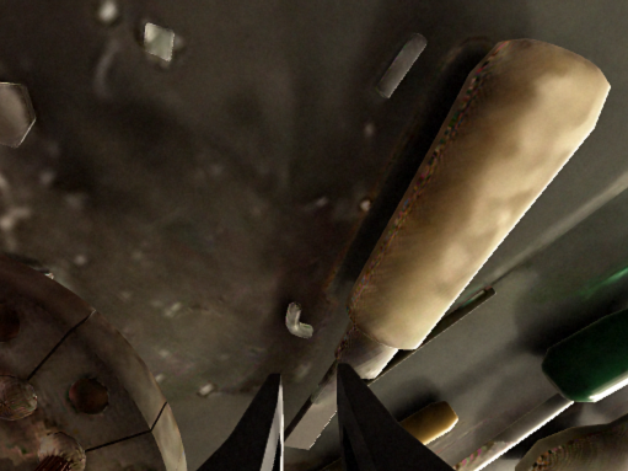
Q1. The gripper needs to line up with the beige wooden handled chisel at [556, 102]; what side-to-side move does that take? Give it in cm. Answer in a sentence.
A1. To line the gripper up with the beige wooden handled chisel, it needs to move 5.0 centimeters right.

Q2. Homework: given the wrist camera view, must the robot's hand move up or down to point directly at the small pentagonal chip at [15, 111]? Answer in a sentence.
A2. As shown by the wrist cam, the gripper reaches the small pentagonal chip at [15, 111] in aim by moving up.

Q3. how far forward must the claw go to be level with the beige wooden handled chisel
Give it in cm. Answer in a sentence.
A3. The fingertips would draw level with the beige wooden handled chisel after a forward move of 0.8 centimeters.

